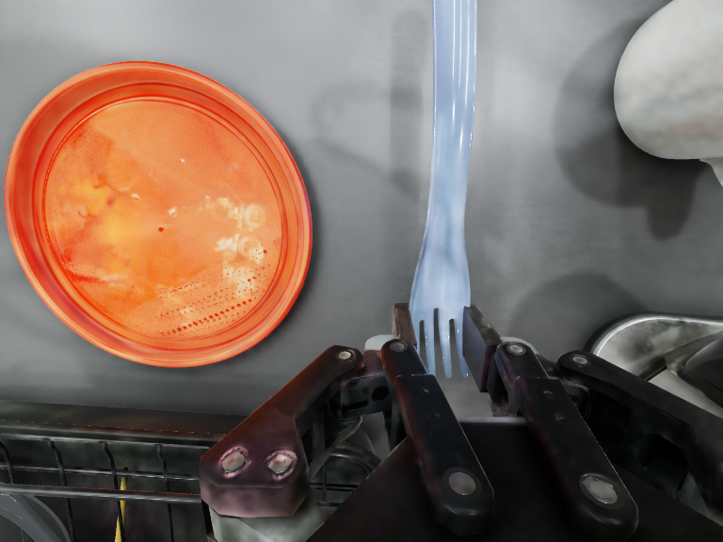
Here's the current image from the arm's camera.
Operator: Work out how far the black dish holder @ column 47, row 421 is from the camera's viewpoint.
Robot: Roughly 0.182 m from the viewpoint.
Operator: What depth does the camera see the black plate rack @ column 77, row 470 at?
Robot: Close to 0.184 m.
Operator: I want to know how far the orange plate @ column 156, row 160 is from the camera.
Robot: Estimated at 0.182 m.
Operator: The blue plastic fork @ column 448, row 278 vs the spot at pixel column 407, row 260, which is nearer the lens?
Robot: The blue plastic fork @ column 448, row 278 is closer.
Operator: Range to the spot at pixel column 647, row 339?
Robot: The depth is 0.190 m.
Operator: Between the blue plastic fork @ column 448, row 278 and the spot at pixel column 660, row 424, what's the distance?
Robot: It's about 0.085 m.
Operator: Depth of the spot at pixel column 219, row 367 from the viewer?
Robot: It's about 0.215 m away.
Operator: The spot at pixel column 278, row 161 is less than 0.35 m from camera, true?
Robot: yes
